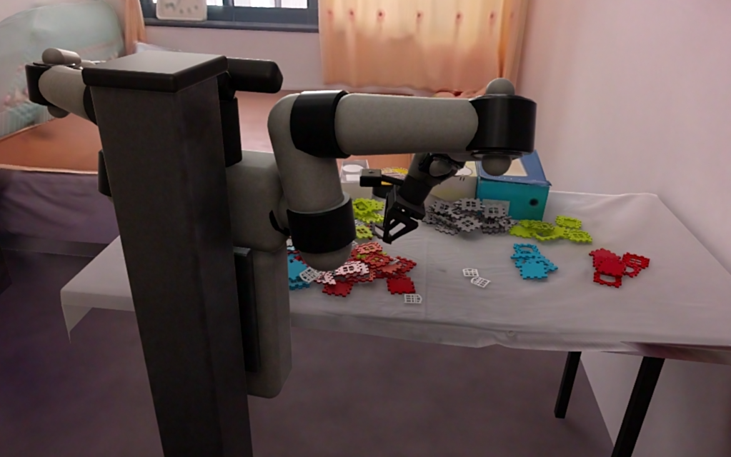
**Question:** Measure how far the blue solid tile at pixel column 532, row 272 and the red solid tile at pixel column 345, row 286 are from each other. Reply in plain English.
**Answer:** distance from the blue solid tile at pixel column 532, row 272 to the red solid tile at pixel column 345, row 286 is roughly 38.5 centimetres

**Question:** Report the depth value at the blue solid tile at pixel column 532, row 272. Reply in plain English.
**Answer:** The camera sees the blue solid tile at pixel column 532, row 272 at a depth of 112.3 centimetres.

**Question:** Tell me: the point at column 192, row 94 or the red solid tile at pixel column 345, row 286, which is nearer the camera? Reply in plain English.
**Answer:** For the point at column 192, row 94 versus the red solid tile at pixel column 345, row 286, closer to the camera is the point at column 192, row 94.

**Question:** Given 60 centimetres, is the point at column 630, row 453 nearer the camera than that? Return a boolean.
**Answer:** False

**Question:** depth from camera for the point at column 146, row 201
Reply in plain English.
**Answer:** The camera's distance to the point at column 146, row 201 comes out to 63.3 centimetres.

**Question:** What is the direct line distance between the point at column 630, row 453 and the point at column 249, row 284? Reply in plain English.
**Answer:** The distance of the point at column 630, row 453 from the point at column 249, row 284 is about 97.3 centimetres.

**Question:** Find the distance between the point at column 157, row 223 and the camera. Reply in plain English.
**Answer:** The distance between the lens and the point at column 157, row 223 is 64.3 centimetres.

**Question:** Can you tell how far the point at column 249, row 284 is from the camera? Reply in plain English.
**Answer:** In this image, the depth of the point at column 249, row 284 is roughly 80.6 centimetres.

